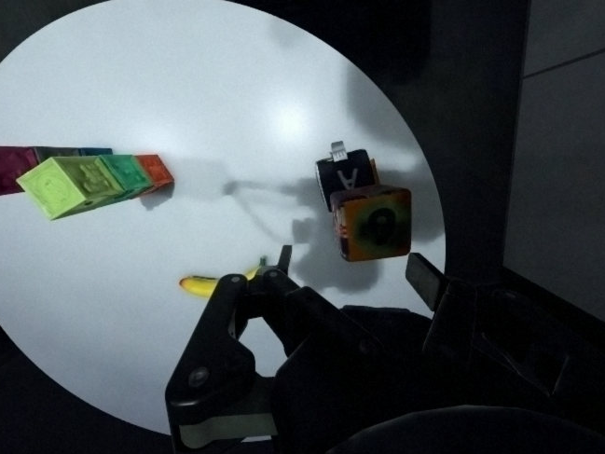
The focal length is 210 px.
Estimate how far from the lens the orange number cube located at (x=384, y=231) is. [mm] Answer in JSON.
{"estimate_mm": 233}
Tell me if the orange number cube located at (x=384, y=231) is wider than 160 millimetres. Answer in JSON.
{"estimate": false}
How far into the scene is the orange block located at (x=160, y=181), counting from the camera (mm)? Answer in JSON.
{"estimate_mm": 350}
Hey, which is nearer the camera, the light green block located at (x=71, y=185) or the green block located at (x=130, y=182)? Answer in JSON.
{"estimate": "light green block"}
